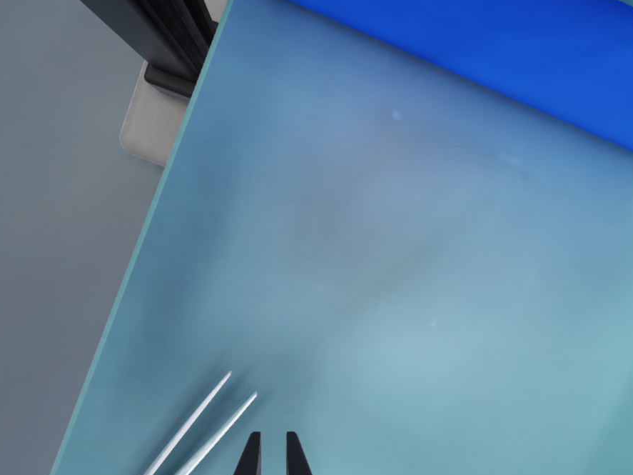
<question>How should the jaws travel relative to themselves to get to the surface at (613, 83)?</question>
<answer>110 mm right, 121 mm up, 17 mm forward.</answer>
